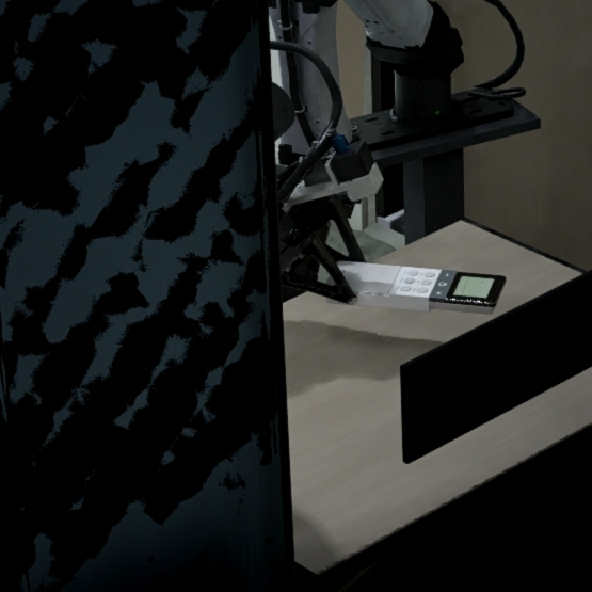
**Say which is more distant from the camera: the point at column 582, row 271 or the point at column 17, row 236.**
The point at column 582, row 271.

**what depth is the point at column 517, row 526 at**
Around 7.9 feet.

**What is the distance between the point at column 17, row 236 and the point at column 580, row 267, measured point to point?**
Around 5.0 feet.

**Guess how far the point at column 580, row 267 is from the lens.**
Around 11.0 feet.

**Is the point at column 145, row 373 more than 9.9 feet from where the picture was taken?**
No.

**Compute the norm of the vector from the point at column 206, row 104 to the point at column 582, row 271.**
Around 4.6 feet.

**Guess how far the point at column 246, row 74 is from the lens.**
Around 6.7 feet.

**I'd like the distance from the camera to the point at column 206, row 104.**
Around 6.7 feet.

